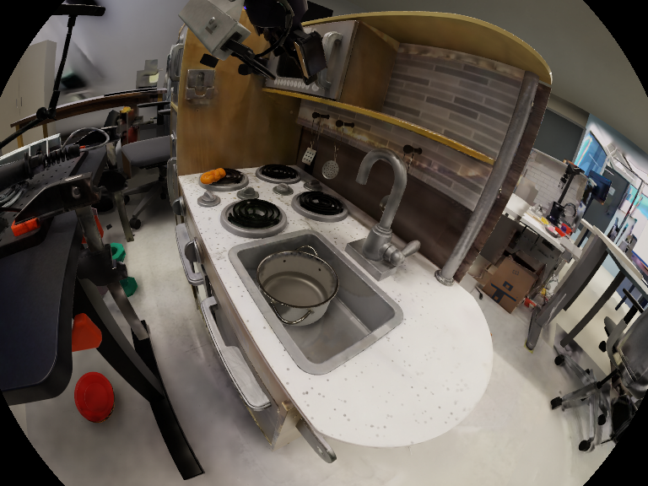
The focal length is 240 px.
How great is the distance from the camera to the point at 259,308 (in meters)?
0.301

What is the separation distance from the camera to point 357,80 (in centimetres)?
38.0

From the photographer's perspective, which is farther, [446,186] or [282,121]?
[282,121]

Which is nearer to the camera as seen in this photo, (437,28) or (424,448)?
(437,28)

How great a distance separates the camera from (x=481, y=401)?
746 millimetres

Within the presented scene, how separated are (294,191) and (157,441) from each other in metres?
0.861

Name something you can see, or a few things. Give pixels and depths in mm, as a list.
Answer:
- red disc [99, 394]: 442 mm
- desk chair [560, 357]: 891 mm
- faucet [364, 169]: 403 mm
- big carton [514, 291]: 1211 mm
- pot [296, 288]: 437 mm

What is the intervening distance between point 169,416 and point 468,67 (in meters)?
1.098

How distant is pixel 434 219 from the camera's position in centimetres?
45.6

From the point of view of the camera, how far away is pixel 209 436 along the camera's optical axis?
514mm

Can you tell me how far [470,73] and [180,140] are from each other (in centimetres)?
65.5

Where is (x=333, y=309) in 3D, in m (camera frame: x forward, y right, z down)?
(0.416, 0.017, 0.115)

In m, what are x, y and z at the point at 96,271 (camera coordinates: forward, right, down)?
(0.179, -0.241, 0.030)

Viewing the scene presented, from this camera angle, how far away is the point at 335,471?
0.506 m

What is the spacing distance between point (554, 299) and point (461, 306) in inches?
56.64

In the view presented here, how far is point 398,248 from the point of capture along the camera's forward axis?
498 mm

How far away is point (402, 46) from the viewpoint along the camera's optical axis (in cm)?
36.9

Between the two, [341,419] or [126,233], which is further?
[126,233]
